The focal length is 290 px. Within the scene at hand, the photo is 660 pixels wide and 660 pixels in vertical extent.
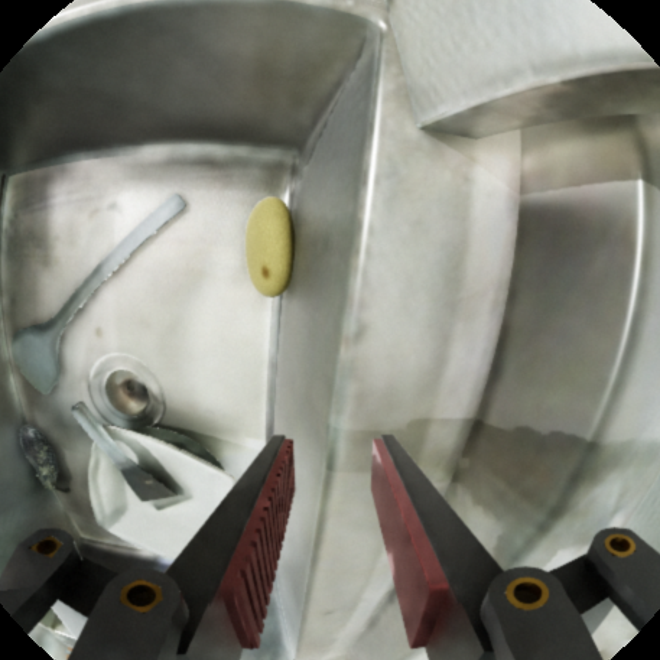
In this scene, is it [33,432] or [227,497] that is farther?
[33,432]

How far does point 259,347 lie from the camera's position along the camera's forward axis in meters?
0.33

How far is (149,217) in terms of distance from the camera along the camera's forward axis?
0.833 ft

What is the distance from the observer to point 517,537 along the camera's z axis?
9.4cm

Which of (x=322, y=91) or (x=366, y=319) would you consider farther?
(x=322, y=91)

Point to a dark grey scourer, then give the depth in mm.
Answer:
[38, 454], 245 mm

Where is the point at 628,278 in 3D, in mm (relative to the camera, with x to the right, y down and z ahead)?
(105, -19, 63)

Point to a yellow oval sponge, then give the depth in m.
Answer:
(266, 233), 0.240 m

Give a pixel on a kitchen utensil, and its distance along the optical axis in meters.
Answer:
[148,484], 0.291 meters

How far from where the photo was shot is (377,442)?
0.307ft

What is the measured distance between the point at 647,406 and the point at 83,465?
0.58m

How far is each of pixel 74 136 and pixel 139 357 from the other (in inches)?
10.28

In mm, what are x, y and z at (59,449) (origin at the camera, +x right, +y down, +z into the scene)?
(-412, 178, 283)

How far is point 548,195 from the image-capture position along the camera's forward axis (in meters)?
0.10

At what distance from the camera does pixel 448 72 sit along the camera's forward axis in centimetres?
6.8

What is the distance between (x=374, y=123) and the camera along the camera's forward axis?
9.0cm

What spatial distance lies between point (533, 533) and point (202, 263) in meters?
0.35

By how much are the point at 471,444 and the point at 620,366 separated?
0.09 metres

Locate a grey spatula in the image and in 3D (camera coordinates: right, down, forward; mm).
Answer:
[31,363], at (-395, 40, 241)

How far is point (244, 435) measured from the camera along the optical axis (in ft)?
1.16
